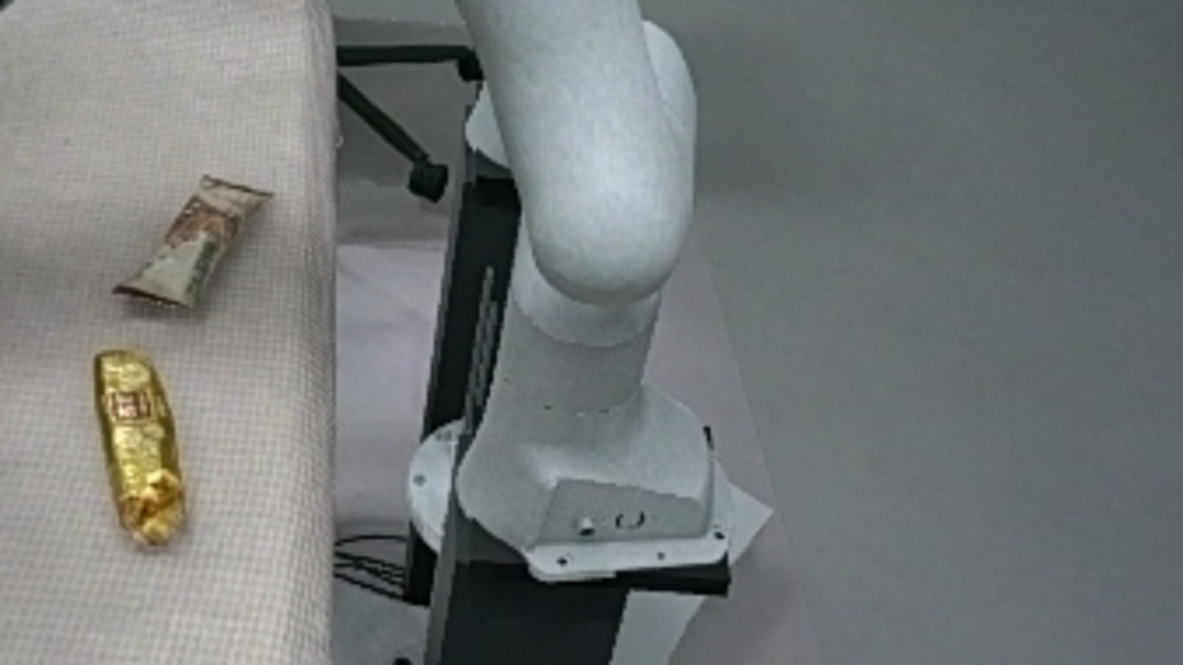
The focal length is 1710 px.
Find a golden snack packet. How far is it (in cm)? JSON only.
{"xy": [138, 411], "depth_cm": 134.1}
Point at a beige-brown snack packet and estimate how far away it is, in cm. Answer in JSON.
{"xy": [190, 250], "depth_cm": 153.1}
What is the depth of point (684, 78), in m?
1.188
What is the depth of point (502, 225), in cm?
175.1
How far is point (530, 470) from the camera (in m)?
1.281
